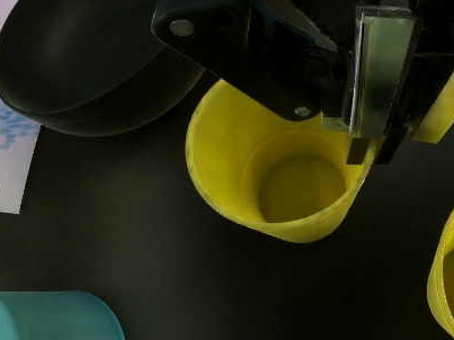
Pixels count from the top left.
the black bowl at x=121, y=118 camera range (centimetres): 22.2
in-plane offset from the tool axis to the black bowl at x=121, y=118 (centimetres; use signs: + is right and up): (-12.8, 3.5)
